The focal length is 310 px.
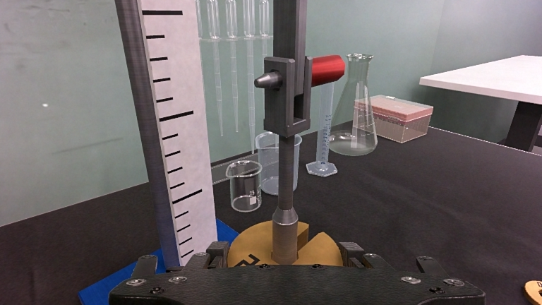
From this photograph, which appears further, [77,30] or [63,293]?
[77,30]

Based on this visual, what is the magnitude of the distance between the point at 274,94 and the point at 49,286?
0.870 feet

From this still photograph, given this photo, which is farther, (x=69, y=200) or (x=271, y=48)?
(x=271, y=48)

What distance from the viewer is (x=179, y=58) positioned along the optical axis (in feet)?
0.508

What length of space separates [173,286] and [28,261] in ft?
0.938

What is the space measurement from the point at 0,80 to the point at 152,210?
1.201ft

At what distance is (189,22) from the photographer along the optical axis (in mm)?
153

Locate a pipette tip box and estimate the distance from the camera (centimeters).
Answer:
(400,126), 51.8 centimeters

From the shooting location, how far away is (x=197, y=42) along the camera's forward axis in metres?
0.159

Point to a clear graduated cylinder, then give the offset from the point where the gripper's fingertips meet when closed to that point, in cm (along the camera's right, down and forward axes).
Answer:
(324,132), offset (6.5, -7.8, 26.2)

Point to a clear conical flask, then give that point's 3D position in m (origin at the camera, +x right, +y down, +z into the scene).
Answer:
(357, 136), at (0.130, -0.024, 0.459)

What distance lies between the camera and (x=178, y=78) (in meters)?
0.157

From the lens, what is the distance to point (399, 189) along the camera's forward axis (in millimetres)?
385

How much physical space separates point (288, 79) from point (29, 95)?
0.582 metres

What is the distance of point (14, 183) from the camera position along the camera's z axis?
534 millimetres

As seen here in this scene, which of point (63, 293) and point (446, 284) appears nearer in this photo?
point (446, 284)

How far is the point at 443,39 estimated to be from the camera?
50.85 inches

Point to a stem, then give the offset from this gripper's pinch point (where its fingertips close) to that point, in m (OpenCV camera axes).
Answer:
[280, 103], offset (-0.003, -0.068, -0.040)

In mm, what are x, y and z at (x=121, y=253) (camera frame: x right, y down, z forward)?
(-139, 94, 283)

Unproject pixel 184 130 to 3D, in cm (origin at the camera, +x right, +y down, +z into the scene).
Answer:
(-4.8, -1.2, 16.9)

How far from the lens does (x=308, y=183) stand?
399mm

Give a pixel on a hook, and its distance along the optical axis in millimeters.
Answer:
[284,46], 99 millimeters
